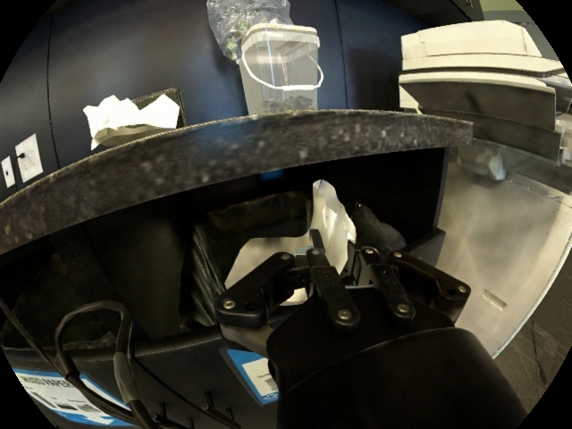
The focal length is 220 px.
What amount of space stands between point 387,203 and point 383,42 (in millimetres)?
927

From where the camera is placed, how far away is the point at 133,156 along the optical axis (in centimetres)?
9.0

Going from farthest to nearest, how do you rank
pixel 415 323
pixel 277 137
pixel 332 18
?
1. pixel 332 18
2. pixel 277 137
3. pixel 415 323

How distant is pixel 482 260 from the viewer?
465mm

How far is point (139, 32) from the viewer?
408mm

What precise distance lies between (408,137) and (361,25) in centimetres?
96.6

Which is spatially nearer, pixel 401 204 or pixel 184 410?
pixel 184 410

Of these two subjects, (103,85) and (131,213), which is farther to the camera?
(103,85)

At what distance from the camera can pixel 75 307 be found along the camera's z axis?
0.38 metres

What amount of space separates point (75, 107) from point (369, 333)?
897mm

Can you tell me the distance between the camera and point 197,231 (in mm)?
493

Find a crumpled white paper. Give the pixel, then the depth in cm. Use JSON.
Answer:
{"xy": [123, 115], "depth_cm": 17.6}

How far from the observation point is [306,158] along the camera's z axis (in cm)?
13.0

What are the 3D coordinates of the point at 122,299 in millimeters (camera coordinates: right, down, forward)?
(-150, 78, 149)

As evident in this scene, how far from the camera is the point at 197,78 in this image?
0.56m

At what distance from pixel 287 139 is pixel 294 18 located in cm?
83.2

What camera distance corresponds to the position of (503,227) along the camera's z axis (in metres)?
0.39

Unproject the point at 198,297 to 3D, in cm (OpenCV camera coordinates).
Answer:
(-14.1, 13.3, 31.3)
